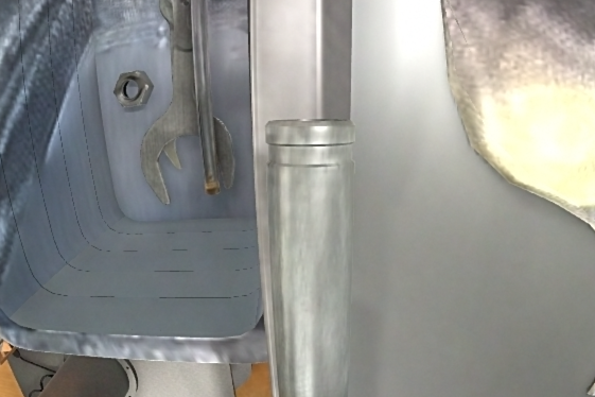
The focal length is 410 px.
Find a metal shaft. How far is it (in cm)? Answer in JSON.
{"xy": [318, 217], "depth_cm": 8.1}
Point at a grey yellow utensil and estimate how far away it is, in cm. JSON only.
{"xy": [590, 66], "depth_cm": 12.6}
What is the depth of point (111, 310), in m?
0.344
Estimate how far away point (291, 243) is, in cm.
8.4
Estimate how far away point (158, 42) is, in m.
0.451
